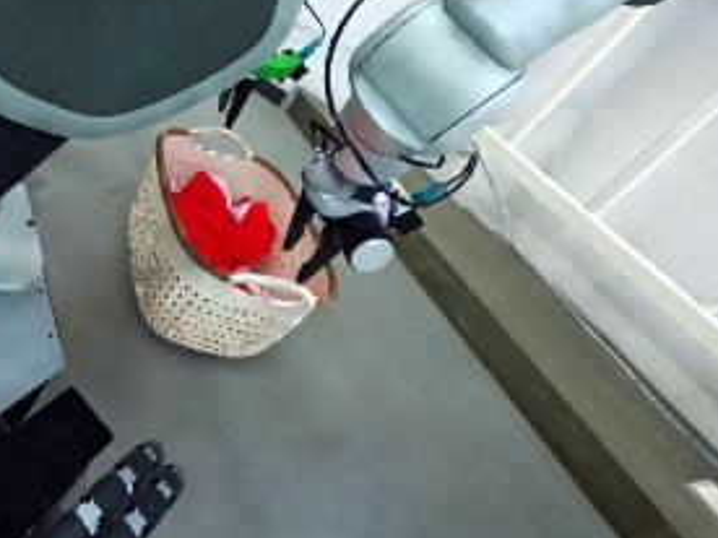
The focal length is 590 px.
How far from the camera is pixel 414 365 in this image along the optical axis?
42.27 inches

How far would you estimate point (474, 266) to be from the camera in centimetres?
132.4

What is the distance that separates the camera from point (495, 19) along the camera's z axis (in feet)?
1.125

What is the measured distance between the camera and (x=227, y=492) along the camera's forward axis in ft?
2.161

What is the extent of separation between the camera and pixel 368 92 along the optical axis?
15.32 inches

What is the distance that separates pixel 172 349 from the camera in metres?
0.727

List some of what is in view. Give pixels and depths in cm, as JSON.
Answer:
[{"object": "laundry basket", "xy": [175, 248], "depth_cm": 65.1}]

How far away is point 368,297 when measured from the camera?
44.44 inches

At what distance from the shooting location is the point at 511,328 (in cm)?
121.9

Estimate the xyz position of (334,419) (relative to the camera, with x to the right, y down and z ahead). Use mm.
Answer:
(-56, 183, 851)
